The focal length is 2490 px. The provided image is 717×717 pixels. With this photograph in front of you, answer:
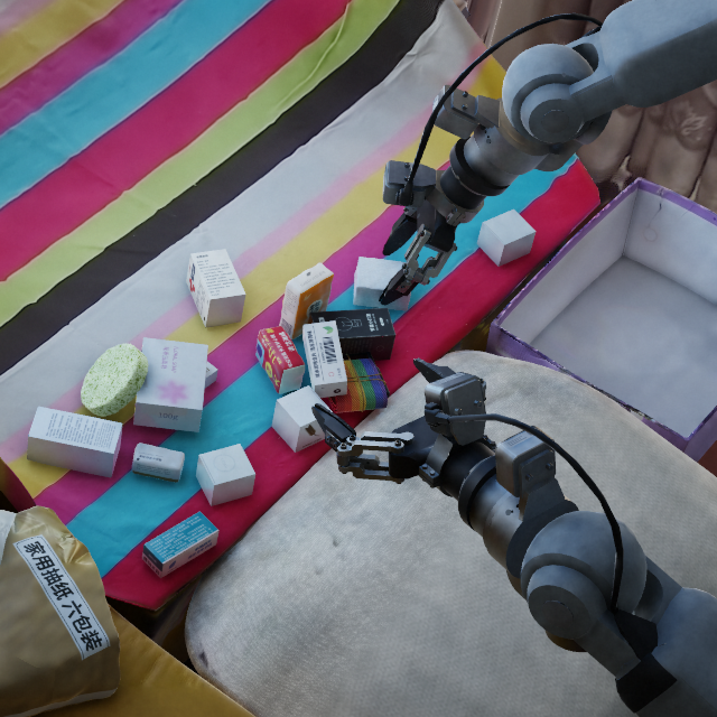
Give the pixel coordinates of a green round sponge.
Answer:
(104,378)

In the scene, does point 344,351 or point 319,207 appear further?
point 319,207

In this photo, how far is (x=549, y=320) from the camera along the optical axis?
2.799m

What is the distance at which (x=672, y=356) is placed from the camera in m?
2.795

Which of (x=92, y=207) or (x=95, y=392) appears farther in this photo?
(x=92, y=207)

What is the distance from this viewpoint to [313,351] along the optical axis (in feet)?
8.186

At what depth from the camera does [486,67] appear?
2823 millimetres

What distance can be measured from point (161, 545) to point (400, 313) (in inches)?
16.83

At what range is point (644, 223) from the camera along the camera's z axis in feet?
9.348

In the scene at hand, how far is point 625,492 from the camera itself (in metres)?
2.415

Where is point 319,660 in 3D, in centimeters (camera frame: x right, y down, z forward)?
(-3.6, 27.8, 229.3)

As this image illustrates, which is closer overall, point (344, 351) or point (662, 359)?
point (344, 351)

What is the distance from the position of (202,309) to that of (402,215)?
23.6 centimetres

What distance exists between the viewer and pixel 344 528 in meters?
2.359

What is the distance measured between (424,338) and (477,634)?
42.6 cm

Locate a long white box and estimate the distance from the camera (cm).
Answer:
(55, 427), 240.7 cm

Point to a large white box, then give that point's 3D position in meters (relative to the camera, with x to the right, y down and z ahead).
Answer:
[179,368], at (-0.177, 0.009, 2.467)

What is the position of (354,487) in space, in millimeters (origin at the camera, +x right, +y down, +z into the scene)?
(-4, 125, 2397)

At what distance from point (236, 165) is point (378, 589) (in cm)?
62.9

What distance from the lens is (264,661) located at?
230.8 centimetres

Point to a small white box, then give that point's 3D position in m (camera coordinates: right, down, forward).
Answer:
[226,477], at (-0.127, 0.115, 2.400)
